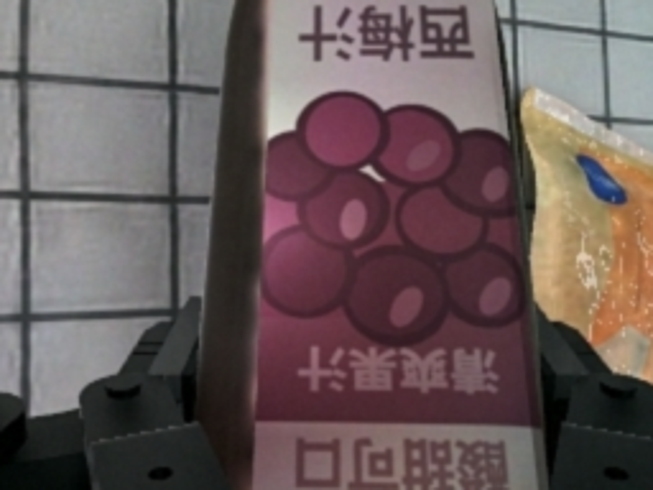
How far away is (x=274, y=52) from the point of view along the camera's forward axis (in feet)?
0.446

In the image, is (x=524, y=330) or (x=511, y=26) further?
(x=511, y=26)

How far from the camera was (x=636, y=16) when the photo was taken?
34.9cm

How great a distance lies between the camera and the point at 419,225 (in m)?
0.122

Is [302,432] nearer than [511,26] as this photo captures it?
Yes

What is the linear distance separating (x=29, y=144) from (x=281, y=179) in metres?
0.152

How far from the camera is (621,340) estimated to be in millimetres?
297

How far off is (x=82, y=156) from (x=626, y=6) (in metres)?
0.245

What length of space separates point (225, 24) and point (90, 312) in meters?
0.110

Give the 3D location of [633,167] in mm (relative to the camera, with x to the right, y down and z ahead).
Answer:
(131, -33, 332)

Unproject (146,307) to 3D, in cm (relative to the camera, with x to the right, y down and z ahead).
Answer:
(-6.0, 2.1, 26.0)

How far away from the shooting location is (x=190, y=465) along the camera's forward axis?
0.081 metres

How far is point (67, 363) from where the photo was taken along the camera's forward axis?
0.249 metres

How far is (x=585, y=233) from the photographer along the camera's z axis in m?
0.298

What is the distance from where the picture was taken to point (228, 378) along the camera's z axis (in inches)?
4.46

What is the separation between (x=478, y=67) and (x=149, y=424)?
3.18 inches

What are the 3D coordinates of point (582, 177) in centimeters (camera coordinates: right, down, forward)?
(10.0, -2.6, 30.4)

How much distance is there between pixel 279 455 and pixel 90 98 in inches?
7.15

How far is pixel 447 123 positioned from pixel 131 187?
0.510 ft

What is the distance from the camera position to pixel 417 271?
11.9 centimetres
